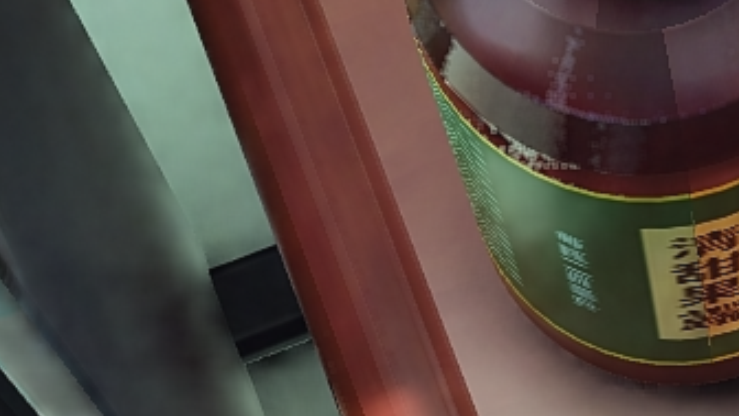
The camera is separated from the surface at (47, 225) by 69.7 centimetres.
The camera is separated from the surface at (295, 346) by 133.6 centimetres.
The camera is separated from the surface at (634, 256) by 45.6 centimetres.
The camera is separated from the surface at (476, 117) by 42.8 centimetres.
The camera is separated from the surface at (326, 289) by 54.2 centimetres.
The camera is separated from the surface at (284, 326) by 131.3 centimetres.
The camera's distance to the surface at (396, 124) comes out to 54.5 centimetres.
